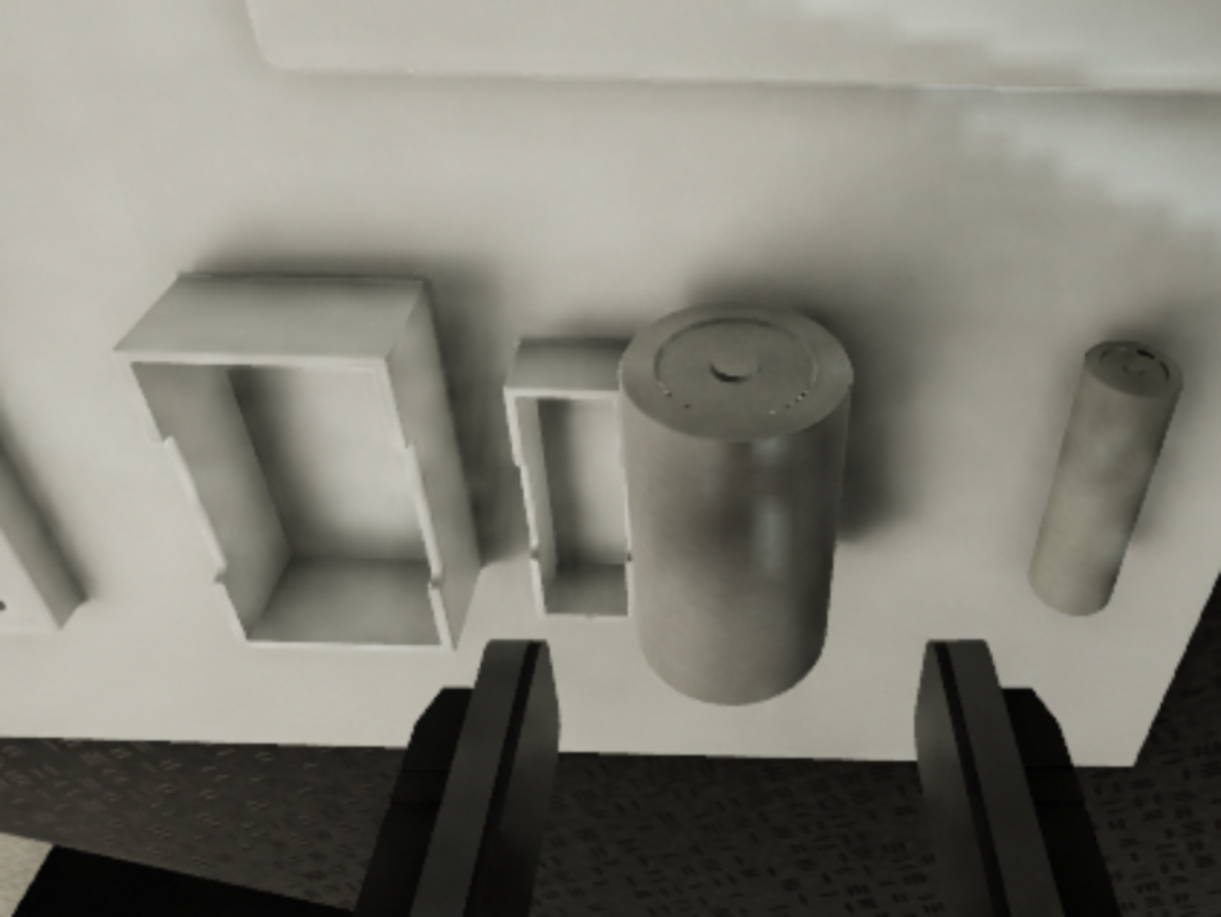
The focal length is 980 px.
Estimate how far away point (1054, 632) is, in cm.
19.9
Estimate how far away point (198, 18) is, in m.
0.130
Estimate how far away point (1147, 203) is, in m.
0.143
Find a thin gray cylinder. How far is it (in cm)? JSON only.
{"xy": [1066, 568], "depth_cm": 16.9}
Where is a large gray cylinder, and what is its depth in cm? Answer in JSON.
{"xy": [771, 406], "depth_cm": 13.3}
